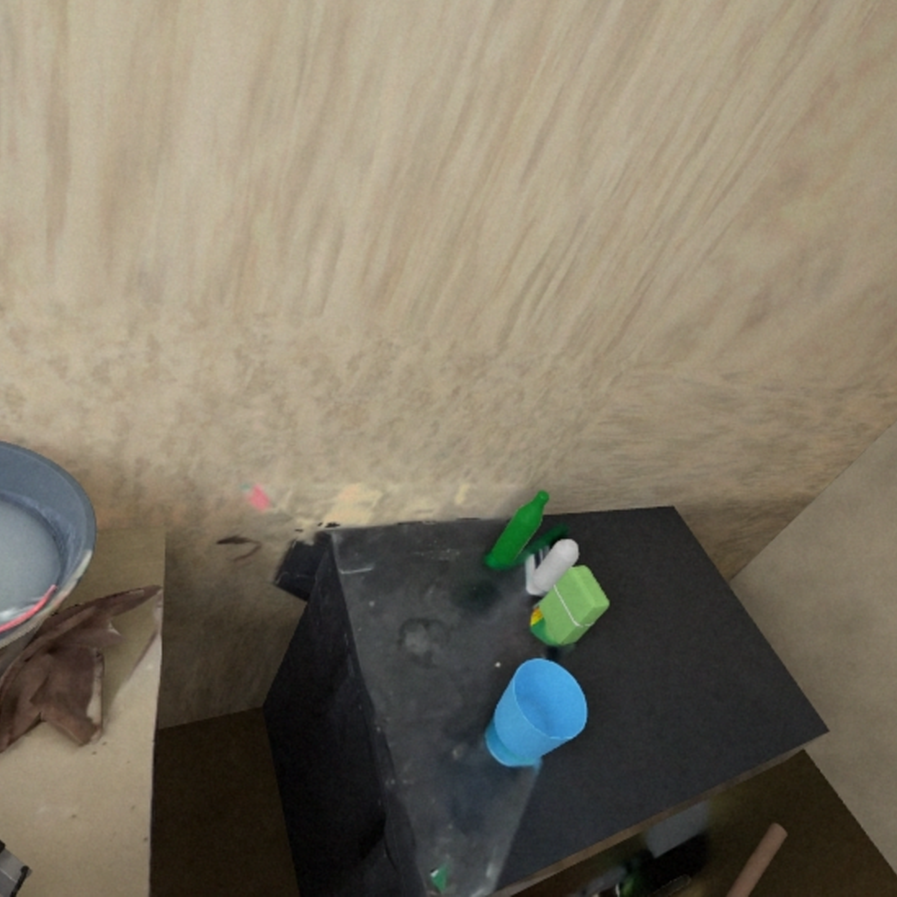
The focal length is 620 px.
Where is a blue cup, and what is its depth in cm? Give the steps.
Location: (522, 724)
Opposite edges: (496, 731), (577, 683)
Size in the image = √((577 − 496)² + (731 − 683)²) = 94 px
Real size ≈ 14.4 cm
Depth = focal length × real size ÷ size in the image = 620 × 14.4 ÷ 94 = 95.0 cm
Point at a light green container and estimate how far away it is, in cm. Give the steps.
Location: (569, 610)
Opposite edges: (552, 586), (592, 624)
Size in the image = √((592 − 552)² + (624 − 586)²) = 55 px
Real size ≈ 9.5 cm
Depth = focal length × real size ÷ size in the image = 620 × 9.5 ÷ 55 = 107.1 cm
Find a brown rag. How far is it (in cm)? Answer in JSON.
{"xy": [75, 698], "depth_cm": 69.8}
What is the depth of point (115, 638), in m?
0.76
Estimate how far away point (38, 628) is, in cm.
67.8
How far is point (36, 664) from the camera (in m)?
0.70
